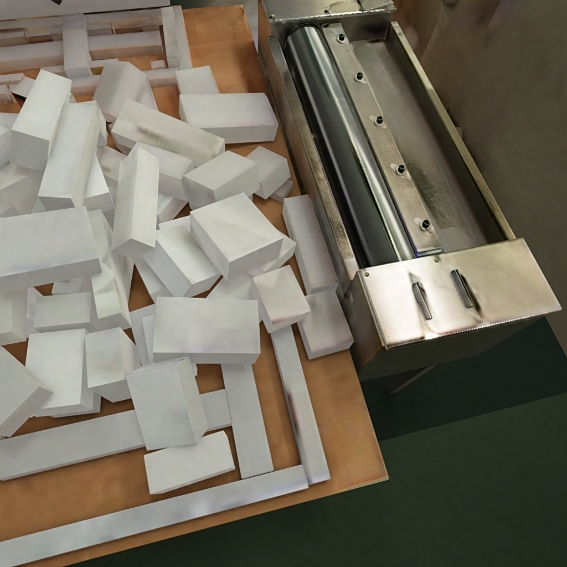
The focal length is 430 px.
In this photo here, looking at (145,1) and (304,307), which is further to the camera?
(145,1)

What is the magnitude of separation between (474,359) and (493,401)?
144mm

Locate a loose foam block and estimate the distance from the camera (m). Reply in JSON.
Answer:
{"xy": [64, 251], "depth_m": 0.597}

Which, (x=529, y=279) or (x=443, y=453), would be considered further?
(x=443, y=453)

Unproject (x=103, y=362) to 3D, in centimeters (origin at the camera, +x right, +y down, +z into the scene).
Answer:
(-26.0, 11.4, 61.6)

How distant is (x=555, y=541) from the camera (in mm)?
1225

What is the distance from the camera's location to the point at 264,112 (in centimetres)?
93.3

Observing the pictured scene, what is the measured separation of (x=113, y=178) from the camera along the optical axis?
2.751 ft

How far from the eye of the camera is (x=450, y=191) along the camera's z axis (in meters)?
0.847

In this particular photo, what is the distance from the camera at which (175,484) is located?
1.915 feet

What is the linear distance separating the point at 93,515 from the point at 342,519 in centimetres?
81.0

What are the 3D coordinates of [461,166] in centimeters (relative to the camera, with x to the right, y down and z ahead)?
(35.0, -22.9, 83.8)

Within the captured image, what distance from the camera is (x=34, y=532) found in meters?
0.620

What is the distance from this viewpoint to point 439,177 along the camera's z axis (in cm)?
86.2

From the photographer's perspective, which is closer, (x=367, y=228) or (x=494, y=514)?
(x=367, y=228)

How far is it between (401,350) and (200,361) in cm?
31.8

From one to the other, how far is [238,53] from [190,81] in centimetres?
19.8

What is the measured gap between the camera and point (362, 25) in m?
0.997

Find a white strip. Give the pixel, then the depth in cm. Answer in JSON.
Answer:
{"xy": [252, 489], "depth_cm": 63.5}
